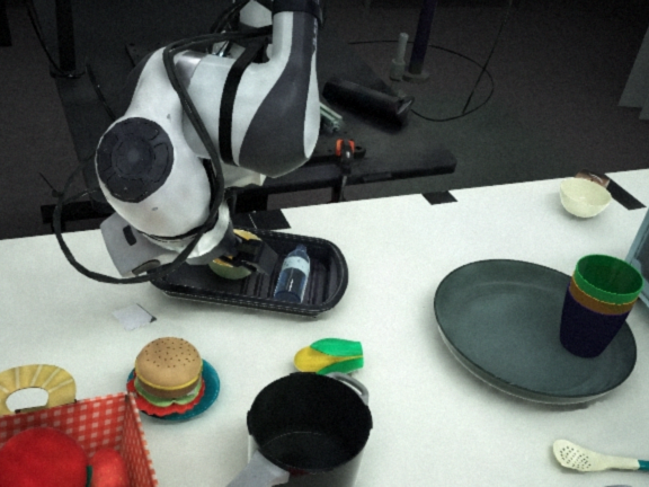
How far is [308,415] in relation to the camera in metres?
0.808

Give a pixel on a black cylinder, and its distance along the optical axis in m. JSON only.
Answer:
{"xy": [336, 86], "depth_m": 1.398}

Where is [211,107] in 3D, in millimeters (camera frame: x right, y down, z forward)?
(-101, -121, 688)

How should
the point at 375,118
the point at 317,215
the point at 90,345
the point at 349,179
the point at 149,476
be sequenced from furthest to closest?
the point at 375,118
the point at 349,179
the point at 317,215
the point at 90,345
the point at 149,476

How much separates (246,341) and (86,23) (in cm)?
92.3

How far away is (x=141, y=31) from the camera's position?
155.7cm

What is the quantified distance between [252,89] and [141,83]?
0.103 metres

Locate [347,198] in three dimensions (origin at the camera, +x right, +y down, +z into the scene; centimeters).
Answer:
(7.9, -15.3, 267.4)

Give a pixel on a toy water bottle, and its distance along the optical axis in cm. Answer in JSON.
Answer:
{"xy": [296, 283], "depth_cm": 96.8}

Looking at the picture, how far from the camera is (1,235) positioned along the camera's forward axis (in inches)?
89.21

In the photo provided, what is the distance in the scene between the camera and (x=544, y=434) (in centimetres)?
87.0

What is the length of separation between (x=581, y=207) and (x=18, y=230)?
1694 mm

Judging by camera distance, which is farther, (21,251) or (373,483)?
(21,251)

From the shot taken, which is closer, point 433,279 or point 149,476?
point 149,476

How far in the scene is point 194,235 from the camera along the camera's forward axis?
0.748 m

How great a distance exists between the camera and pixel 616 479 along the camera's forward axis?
83.2 cm

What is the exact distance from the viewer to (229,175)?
820 mm

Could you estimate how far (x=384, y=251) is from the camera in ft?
3.641

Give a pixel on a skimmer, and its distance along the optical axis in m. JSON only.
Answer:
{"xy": [595, 465], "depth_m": 0.838}

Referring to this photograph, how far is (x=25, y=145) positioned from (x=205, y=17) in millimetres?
1296

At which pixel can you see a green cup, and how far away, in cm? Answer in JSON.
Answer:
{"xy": [588, 274], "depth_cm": 97.0}

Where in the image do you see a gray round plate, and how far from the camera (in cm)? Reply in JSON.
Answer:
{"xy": [489, 315], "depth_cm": 101.7}

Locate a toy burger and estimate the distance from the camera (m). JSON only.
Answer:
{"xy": [170, 380], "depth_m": 0.781}
